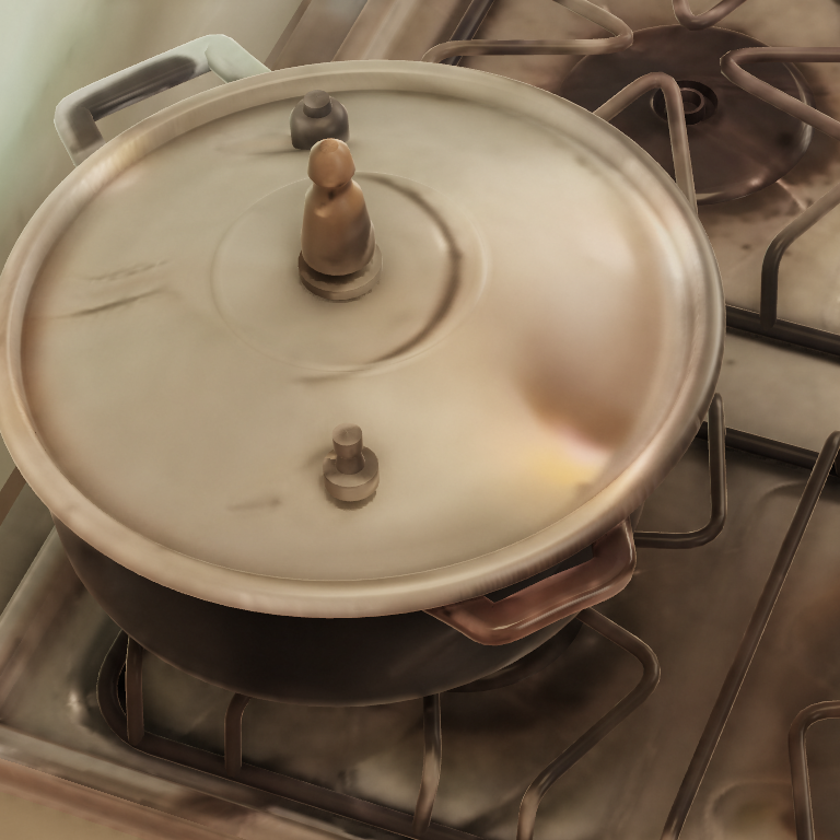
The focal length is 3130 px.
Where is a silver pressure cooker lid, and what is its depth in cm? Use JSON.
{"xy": [170, 445], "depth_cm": 101.4}
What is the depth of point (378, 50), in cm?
134.0
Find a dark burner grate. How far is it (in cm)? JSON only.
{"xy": [115, 715], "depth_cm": 111.5}
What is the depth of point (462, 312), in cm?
101.7
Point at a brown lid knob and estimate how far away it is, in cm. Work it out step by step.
Position in the image: (343, 238)
Opposite edges: (303, 219), (370, 219)
Span in pixels = 370 - 303 = 67 px
Actual span ≈ 2.2 cm
Depth = focal length × actual span / span in pixels = 3130 × 2.2 / 67 = 102.8 cm
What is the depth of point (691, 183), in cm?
122.3
